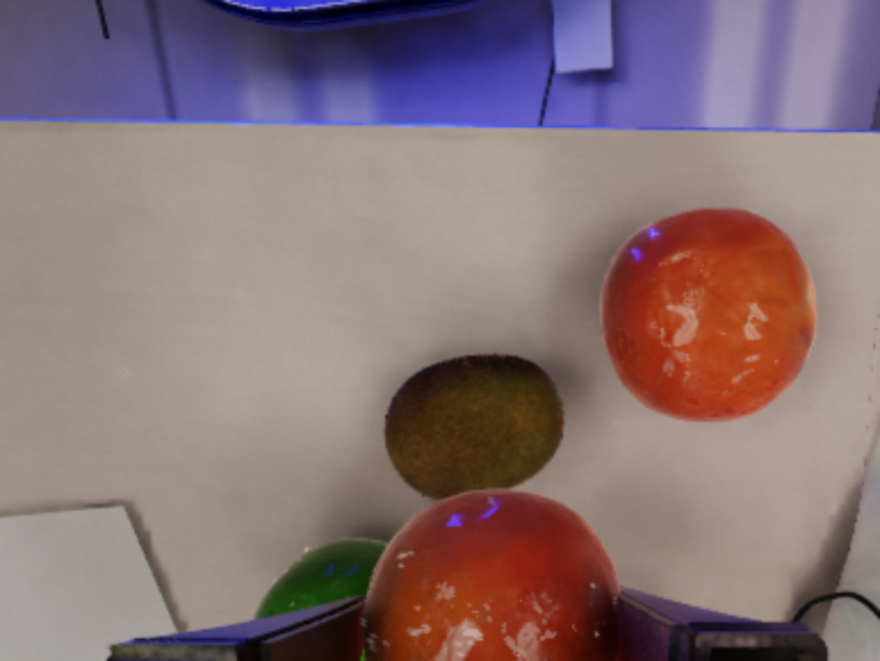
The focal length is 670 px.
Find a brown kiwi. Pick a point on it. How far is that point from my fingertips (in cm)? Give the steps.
Where the fingertips would meet: pixel (497, 606), depth ≈ 20.9 cm
Brown kiwi: pixel (489, 402), depth ≈ 24.6 cm
Forward = object depth - fingertip depth = 24.6 - 20.9 = 3.7 cm
Right of the fingertips ≈ -0.6 cm
Down from the fingertips ≈ -6.3 cm
Total distance = √(forward² + right² + down²) = √(3.7² + (-0.6)² + (-6.3)²) = 7.3 cm
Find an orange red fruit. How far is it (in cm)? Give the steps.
Position in the image: (707, 315)
Edge pixels: (597, 314), (816, 314)
Apparent span = 816 - 597 = 219 px
Real span ≈ 7.2 cm
Distance from the camera = focal length · real span / apparent span = 670 · 7.2 / 219 = 22.0 cm
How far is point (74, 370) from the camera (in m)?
0.294
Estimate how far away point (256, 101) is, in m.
0.931
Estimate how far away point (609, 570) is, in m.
0.188
